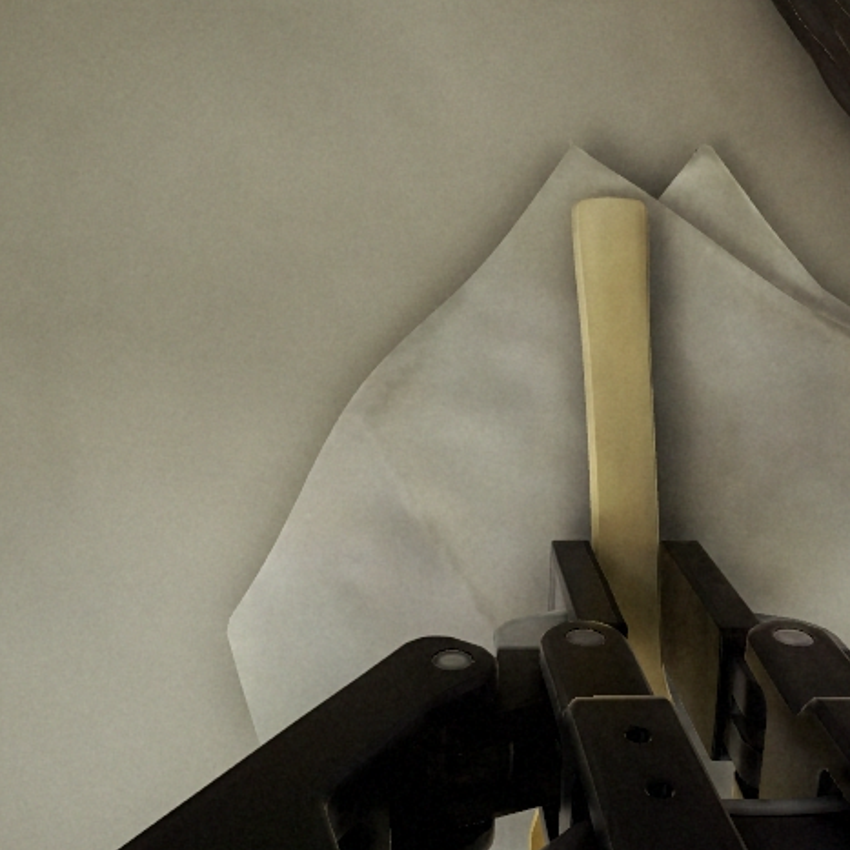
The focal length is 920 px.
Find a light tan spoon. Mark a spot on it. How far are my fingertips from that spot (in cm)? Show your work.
Where the fingertips would meet: at (619, 593), depth ≈ 17.2 cm
Light tan spoon: at (623, 277), depth ≈ 17.3 cm
Forward = object depth − fingertip depth = 17.3 − 17.2 = 0.1 cm
Right of the fingertips ≈ 0.1 cm
Down from the fingertips ≈ -5.9 cm
Straight-line distance = √(forward² + right² + down²) = √(0.1² + 0.1² + (-5.9)²) = 5.9 cm
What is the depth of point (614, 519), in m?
0.167
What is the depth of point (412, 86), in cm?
18.4
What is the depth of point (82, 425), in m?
0.178
